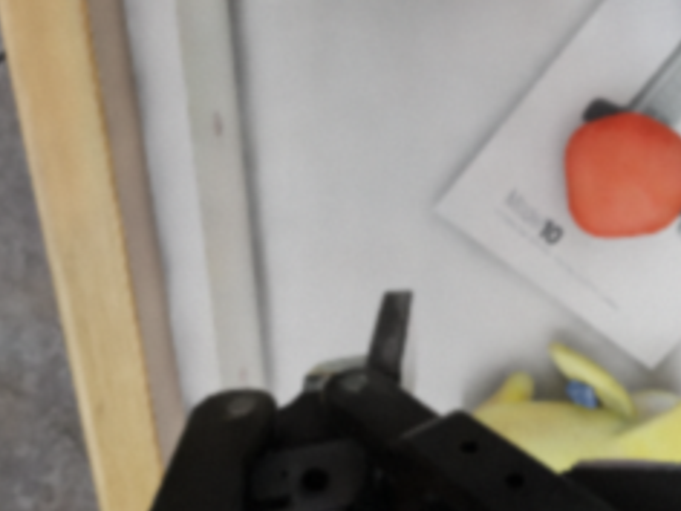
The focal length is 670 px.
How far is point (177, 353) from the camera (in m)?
0.213
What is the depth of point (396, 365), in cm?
12.5
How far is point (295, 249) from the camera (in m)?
0.307
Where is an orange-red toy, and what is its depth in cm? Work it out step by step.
Position in the image: (610, 186)
Opposite edges: (630, 112), (630, 236)
Size in the image = 236 - 112 = 124 px
Physical size ≈ 5.2 cm
Distance from the camera = focal length × physical size / size in the image = 670 × 5.2 / 124 = 28.1 cm
